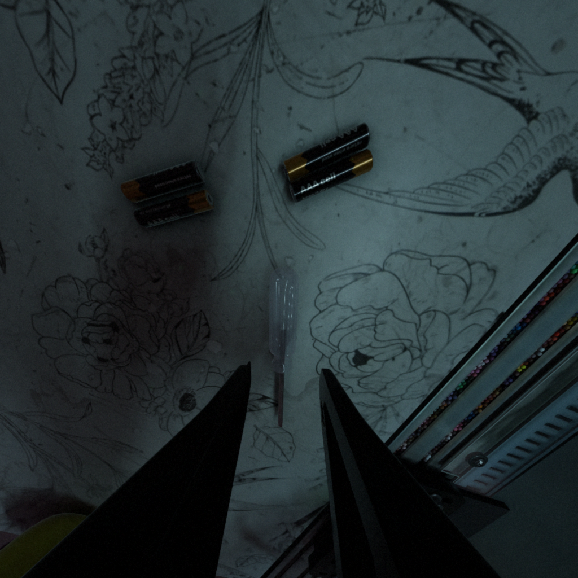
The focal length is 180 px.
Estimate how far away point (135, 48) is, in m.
0.086
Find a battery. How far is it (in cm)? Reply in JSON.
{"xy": [345, 140], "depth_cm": 8.7}
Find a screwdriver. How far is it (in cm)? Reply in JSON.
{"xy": [280, 327], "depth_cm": 11.2}
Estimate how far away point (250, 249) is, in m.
0.115
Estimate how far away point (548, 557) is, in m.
0.222
